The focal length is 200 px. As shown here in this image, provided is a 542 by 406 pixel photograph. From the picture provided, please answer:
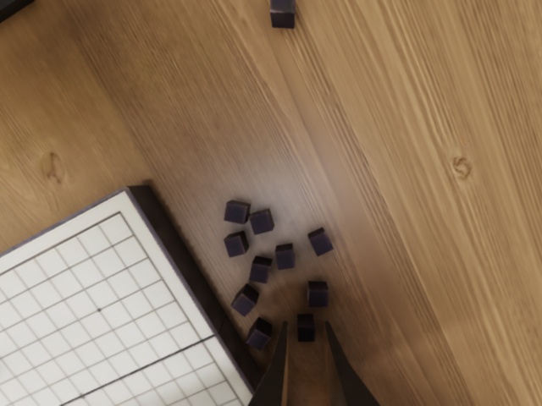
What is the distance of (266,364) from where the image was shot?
0.444 ft

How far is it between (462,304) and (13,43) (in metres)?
0.298

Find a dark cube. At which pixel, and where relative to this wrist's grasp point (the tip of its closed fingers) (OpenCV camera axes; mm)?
[257,334], offset (-29, 2, 2)

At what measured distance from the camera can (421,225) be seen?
0.359 feet

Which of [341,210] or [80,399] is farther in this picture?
[80,399]

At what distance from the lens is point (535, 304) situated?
0.107 m

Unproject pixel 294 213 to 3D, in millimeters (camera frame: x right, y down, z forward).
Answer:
(16, 6, 118)

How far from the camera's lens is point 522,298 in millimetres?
108

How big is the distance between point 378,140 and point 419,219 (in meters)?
0.053

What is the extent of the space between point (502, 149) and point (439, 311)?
104mm

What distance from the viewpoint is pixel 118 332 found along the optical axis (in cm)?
12.5

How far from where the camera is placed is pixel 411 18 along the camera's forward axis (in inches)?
3.75

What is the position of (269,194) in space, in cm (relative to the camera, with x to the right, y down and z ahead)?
(0.1, -0.5, 11.8)

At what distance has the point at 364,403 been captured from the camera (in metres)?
0.072

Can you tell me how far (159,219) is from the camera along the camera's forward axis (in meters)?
0.120

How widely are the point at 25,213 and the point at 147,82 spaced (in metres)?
0.110

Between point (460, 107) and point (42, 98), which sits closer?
point (460, 107)
